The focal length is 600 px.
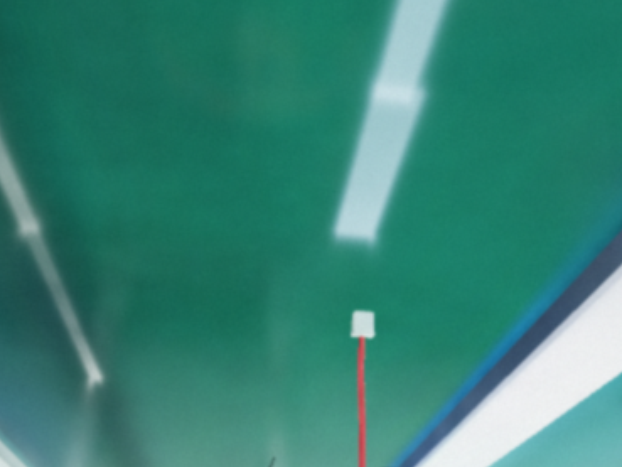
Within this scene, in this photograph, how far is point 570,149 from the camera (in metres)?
0.173

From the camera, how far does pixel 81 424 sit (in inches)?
14.40

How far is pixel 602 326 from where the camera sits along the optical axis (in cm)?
23.4

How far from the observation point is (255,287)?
235 mm

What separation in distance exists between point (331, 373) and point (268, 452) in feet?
0.478

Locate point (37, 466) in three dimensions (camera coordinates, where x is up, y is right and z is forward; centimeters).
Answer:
(-17.6, -20.6, 44.3)

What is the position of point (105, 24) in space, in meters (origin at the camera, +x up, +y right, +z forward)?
(0.048, -0.047, 0.143)

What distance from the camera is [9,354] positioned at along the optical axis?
286mm

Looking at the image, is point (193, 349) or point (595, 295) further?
point (193, 349)

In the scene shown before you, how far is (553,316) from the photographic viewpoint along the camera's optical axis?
0.243 metres

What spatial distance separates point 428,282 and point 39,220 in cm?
14.1

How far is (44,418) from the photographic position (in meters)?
0.358

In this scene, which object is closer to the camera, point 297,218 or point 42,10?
point 42,10

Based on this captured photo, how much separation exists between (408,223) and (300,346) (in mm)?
101

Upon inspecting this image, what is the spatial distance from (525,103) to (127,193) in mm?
120

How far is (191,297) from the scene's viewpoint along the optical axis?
0.241 m

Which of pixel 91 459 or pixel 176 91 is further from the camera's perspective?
pixel 91 459

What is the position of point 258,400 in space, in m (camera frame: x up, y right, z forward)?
(-0.095, -0.029, 0.333)

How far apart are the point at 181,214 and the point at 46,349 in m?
0.131

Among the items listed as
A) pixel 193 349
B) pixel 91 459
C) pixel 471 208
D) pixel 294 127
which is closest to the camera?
pixel 294 127

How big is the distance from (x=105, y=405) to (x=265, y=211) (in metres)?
0.206

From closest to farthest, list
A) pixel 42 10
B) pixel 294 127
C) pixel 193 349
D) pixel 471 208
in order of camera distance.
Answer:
pixel 42 10
pixel 294 127
pixel 471 208
pixel 193 349

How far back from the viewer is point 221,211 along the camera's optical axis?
0.647 ft
